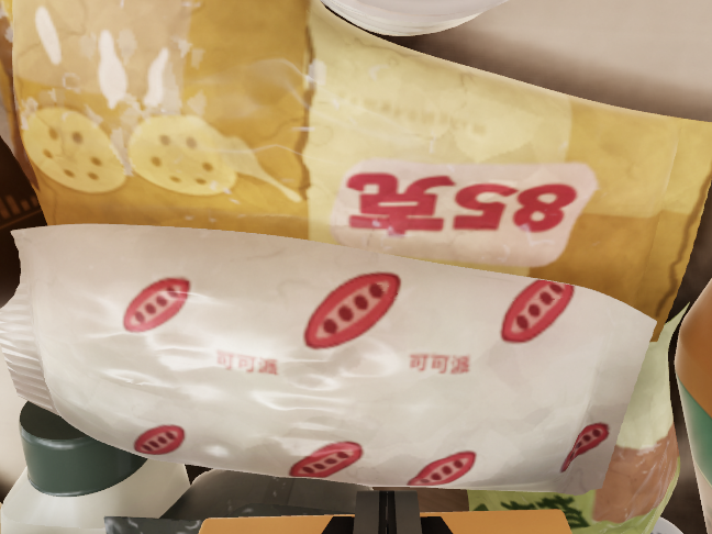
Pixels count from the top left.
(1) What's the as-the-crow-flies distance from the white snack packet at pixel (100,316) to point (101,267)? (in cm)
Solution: about 1.1 cm
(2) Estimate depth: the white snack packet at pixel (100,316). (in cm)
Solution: about 11.4 cm
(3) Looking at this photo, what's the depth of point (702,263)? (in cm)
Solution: about 14.8 cm
